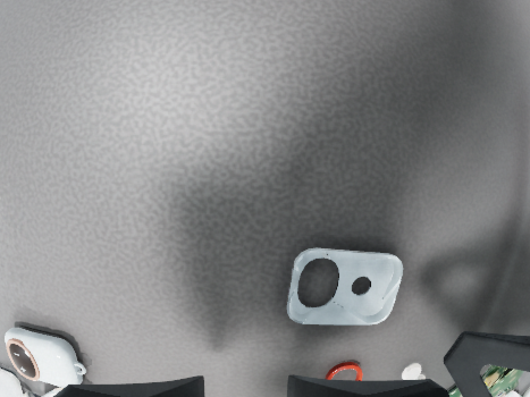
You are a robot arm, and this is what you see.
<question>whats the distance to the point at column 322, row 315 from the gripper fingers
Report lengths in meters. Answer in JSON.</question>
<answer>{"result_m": 0.048}</answer>
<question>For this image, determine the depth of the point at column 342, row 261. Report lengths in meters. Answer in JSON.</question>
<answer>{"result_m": 0.123}</answer>
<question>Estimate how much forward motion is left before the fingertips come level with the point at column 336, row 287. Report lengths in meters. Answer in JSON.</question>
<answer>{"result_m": 0.012}</answer>
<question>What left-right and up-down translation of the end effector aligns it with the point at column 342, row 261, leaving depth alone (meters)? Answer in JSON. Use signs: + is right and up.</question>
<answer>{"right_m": 0.042, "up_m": 0.056}</answer>
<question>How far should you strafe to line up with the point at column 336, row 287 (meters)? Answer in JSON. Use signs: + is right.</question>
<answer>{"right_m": 0.042}</answer>
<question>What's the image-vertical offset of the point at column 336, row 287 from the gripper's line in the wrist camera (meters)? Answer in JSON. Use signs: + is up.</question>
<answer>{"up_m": 0.043}</answer>
